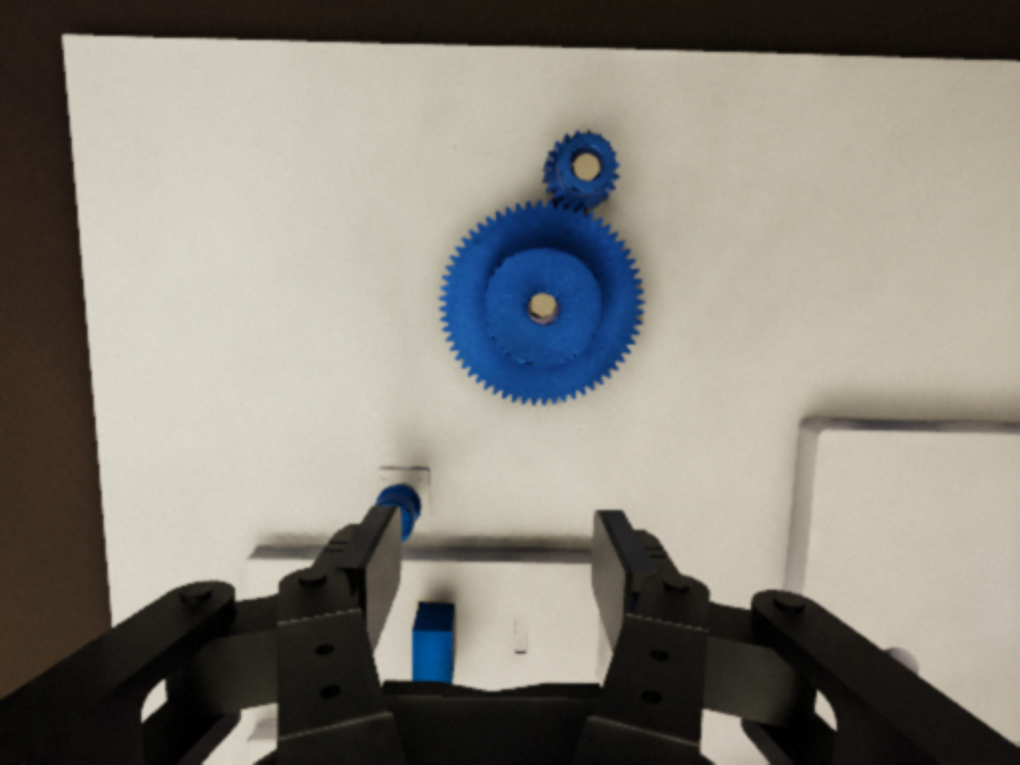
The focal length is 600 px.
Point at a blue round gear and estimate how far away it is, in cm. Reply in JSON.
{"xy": [596, 269], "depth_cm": 18.0}
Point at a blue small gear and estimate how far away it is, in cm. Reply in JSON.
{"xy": [560, 186], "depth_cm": 17.6}
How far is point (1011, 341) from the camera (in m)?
0.19
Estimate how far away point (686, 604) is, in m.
0.10
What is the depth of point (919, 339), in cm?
19.4
